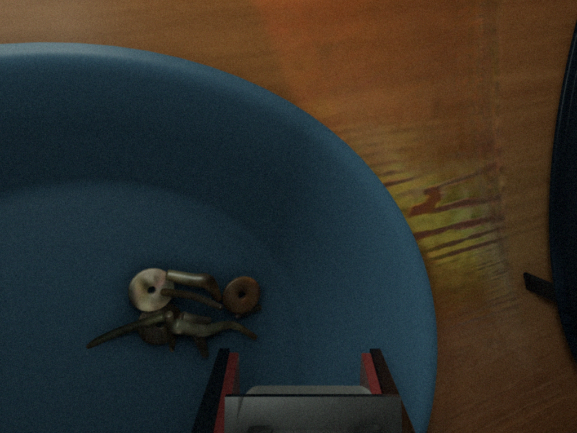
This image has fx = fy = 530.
**Question:** I need to know: is the spot at <282, 207> nearer the camera than the spot at <111, 65> is?
1: Yes
2: No
**Answer:** 2

**Question:** Note to self: check how much farther the spot at <186, 329> is from the camera than the spot at <205, 392>.
1: 29.4 centimeters
2: 6.7 centimeters
3: 61.8 centimeters
4: 14.0 centimeters
**Answer:** 2

**Question:** If you stretched a string from the spot at <282, 207> straight to the spot at <209, 276>, how long would it be?
1: 1.8 centimeters
2: 2.8 centimeters
3: 4.2 centimeters
**Answer:** 3

**Question:** Tell me if the spot at <209, 276> is beyond 10 centimeters from the camera.
1: Yes
2: No
**Answer:** 1

**Question:** Report the depth value at the spot at <118, 431>.
1: 23.5 centimeters
2: 11.3 centimeters
**Answer:** 1

**Question:** Please tell me the depth of the spot at <268, 96> as seen from the camera.
1: 9.9 centimeters
2: 18.0 centimeters
**Answer:** 2

**Question:** Distance, the spot at <118, 431> to the spot at <268, 96>?
1: 16.2 centimeters
2: 28.3 centimeters
**Answer:** 1

